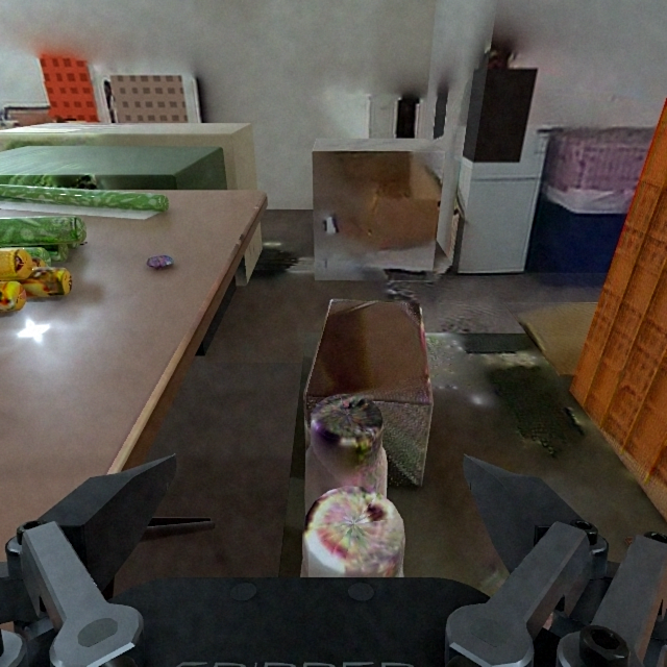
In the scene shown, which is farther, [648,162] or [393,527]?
[648,162]

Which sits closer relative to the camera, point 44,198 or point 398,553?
point 398,553

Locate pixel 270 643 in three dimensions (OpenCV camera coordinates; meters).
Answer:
(-0.009, 0.045, 0.065)

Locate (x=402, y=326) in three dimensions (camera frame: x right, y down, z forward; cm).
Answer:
(9.4, -0.9, 60.7)

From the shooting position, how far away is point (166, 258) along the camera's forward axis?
1.611ft

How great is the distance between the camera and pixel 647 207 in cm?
53.8

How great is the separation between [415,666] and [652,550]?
0.05 meters

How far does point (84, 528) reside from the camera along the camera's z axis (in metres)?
0.10

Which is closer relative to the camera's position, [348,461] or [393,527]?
[393,527]

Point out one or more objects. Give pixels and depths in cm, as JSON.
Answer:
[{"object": "green tube", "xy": [15, 228], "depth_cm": 47.0}]

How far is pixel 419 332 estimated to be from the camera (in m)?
0.59

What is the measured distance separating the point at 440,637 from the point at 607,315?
0.66 m

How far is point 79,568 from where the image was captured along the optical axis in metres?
0.07

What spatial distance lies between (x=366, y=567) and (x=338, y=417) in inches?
4.86

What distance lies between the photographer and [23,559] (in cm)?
8.5

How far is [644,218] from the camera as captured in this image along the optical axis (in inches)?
21.37

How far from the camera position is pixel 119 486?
4.70 inches
